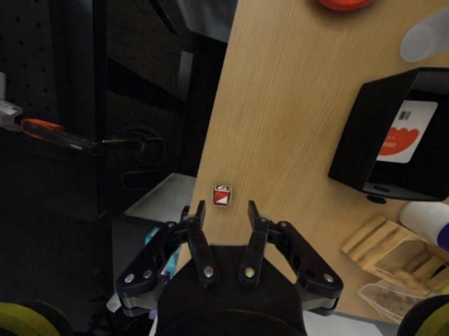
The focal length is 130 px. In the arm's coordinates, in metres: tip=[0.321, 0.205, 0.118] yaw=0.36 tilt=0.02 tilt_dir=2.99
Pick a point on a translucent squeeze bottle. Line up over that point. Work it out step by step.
Translucent squeeze bottle: at (435, 40)
Where the gripper would land: (226, 180)
Error right in the image ≈ 0.262 m
Error up in the image ≈ 0.209 m
Image right, in the arm's axes = (cos(yaw), sin(yaw)) = (cos(0.36), sin(0.36)) = (0.936, 0.352)
Image up, in the arm's axes = (-sin(yaw), cos(yaw)) = (-0.352, 0.936)
Move = error right × image right + error up × image up = 0.262 × (0.936, 0.352) + 0.209 × (-0.352, 0.936) = (0.172, 0.288) m
Goal = tip + move = (0.321, 0.205) + (0.172, 0.288) = (0.493, 0.493) m
Distance to move = √(0.172² + 0.288²) = 0.335 m
Lined up to begin with (within 0.02 m)? 0.335 ≥ 0.02, so no
